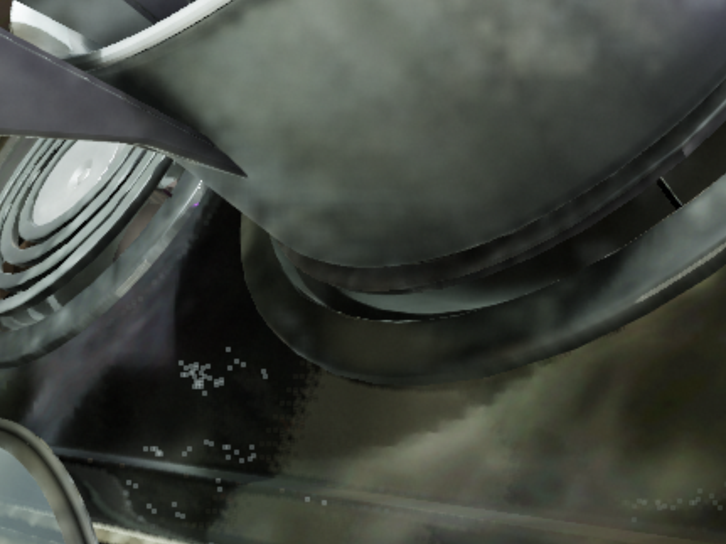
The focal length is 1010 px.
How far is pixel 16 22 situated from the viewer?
24.7cm

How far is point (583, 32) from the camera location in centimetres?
18.3

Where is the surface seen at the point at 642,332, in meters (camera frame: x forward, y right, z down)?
(0.203, 0.057, 0.013)

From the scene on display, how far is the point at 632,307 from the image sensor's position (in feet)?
0.67

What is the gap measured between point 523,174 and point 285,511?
9.4 centimetres

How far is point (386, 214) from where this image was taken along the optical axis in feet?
0.71

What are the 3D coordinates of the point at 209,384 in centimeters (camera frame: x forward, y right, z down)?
(30.2, -4.5, 3.4)

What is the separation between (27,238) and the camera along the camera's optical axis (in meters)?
0.43

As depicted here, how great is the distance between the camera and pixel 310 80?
7.35 inches

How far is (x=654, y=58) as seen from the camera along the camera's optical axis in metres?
0.19

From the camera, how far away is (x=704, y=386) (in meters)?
0.19

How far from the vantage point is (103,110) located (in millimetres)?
193

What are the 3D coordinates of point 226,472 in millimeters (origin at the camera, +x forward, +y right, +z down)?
(268, -36, 53)
